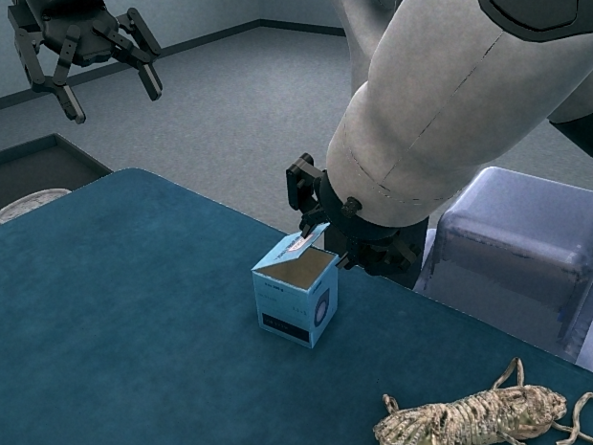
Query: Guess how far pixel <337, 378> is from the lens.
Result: 47.3 cm
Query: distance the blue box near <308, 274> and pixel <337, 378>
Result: 12.6 cm
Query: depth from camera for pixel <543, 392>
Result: 40.1 cm
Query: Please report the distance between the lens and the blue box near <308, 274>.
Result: 54.5 cm
